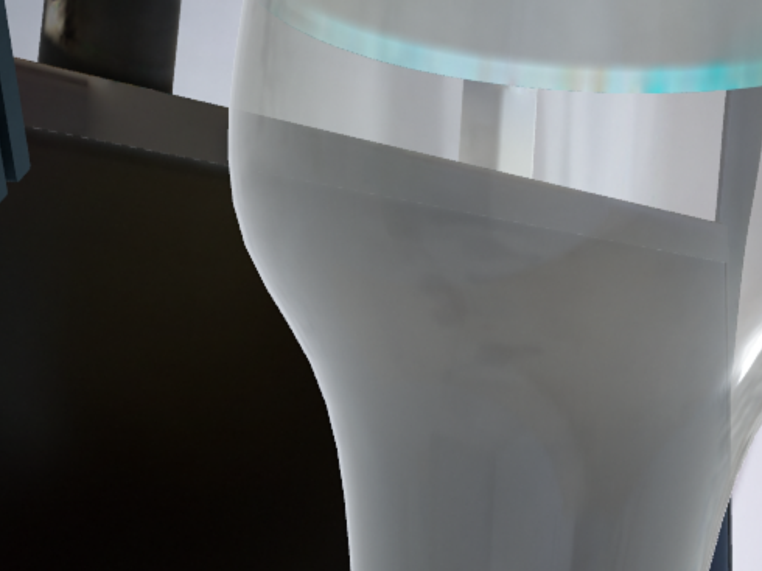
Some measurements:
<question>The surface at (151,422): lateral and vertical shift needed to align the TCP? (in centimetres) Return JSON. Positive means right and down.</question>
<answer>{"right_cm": -10.2, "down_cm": 15.6}</answer>
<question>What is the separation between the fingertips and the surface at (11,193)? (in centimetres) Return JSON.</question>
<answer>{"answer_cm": 23.3}</answer>
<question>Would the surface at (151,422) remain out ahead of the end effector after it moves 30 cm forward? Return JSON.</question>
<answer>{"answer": false}</answer>
